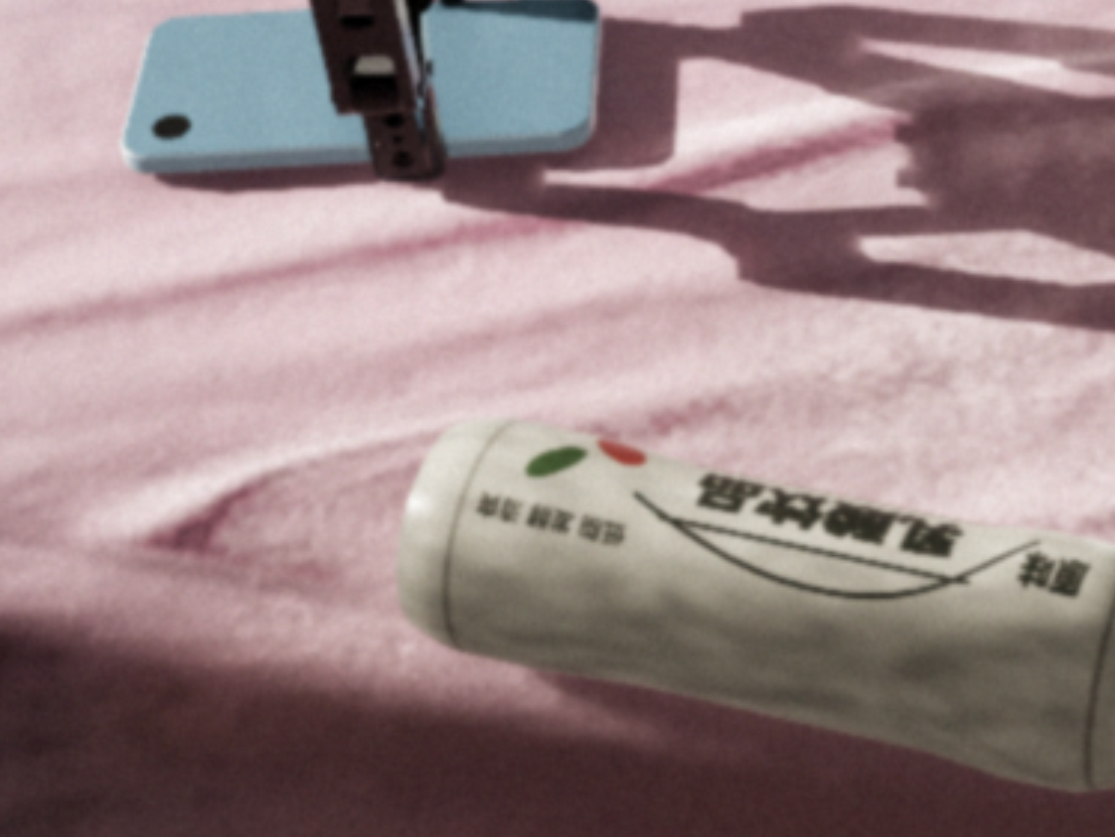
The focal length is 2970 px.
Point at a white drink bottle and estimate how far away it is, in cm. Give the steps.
Pixel: (636, 606)
Opposite edges: (794, 720), (842, 495)
Size in pixels = sqrt((842 - 794)^2 + (720 - 495)^2) = 230 px
Real size: about 5.6 cm
Depth = focal length * real size / size in pixels = 2970 * 5.6 / 230 = 72.3 cm
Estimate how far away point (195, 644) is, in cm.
78.0
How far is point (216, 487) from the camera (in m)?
0.824
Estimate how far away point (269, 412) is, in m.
0.845
